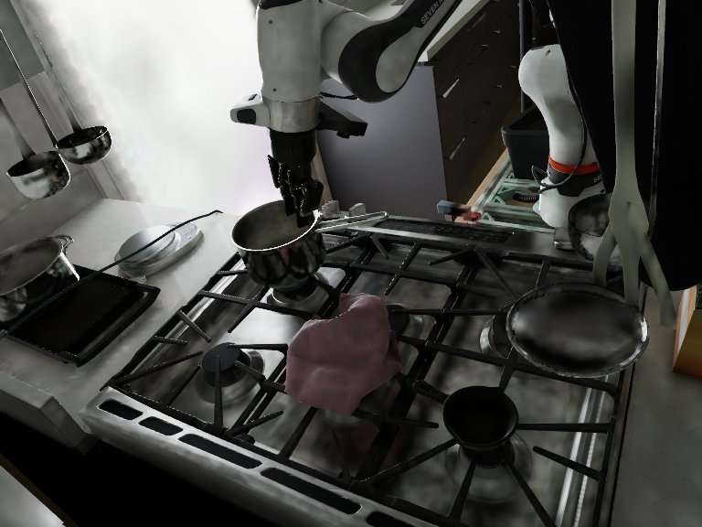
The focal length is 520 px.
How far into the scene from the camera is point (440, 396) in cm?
70.3

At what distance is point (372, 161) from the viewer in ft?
8.148

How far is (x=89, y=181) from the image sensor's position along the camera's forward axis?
1.583 meters

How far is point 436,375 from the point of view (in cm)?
85.4

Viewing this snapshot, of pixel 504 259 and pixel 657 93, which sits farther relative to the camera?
pixel 504 259

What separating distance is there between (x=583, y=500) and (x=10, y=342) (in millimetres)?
1133

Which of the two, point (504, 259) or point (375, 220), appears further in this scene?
point (504, 259)

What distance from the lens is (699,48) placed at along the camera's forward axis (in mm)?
350

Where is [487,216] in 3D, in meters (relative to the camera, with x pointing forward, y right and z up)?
(1.340, 0.351, 0.121)

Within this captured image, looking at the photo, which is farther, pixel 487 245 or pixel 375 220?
pixel 487 245

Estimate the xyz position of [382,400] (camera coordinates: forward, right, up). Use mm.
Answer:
(837, 51, -219)

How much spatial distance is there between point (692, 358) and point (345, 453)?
49.9 cm

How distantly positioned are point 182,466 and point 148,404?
156 mm

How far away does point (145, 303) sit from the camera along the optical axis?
108.8cm

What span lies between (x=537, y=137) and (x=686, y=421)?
2.679ft

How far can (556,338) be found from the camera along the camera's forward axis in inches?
12.67

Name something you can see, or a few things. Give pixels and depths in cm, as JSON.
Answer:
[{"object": "silver pot", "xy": [264, 247], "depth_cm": 109.4}, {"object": "kitchen scale", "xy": [166, 252], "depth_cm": 123.8}, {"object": "hanging ladle", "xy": [90, 155], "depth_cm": 74.9}, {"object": "pink cloth", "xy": [319, 351], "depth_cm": 79.7}, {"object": "shiny silver disc", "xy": [574, 342], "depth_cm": 31.7}]

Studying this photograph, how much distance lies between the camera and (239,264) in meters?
1.161
